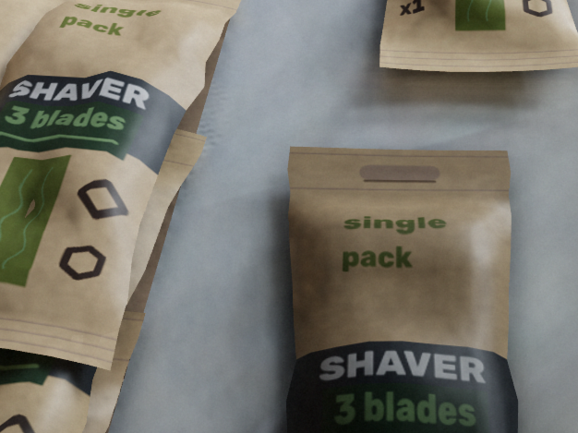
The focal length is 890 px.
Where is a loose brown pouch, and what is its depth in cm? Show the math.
Position in the image: (425, 335)
Edge pixels: (295, 342), (507, 342)
Apparent size = 507 - 295 = 212 px
Real size: about 5.5 cm
Distance = focal length * real size / apparent size = 890 * 5.5 / 212 = 23.1 cm
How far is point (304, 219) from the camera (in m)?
0.248
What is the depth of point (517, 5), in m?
0.291
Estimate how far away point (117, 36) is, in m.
0.276
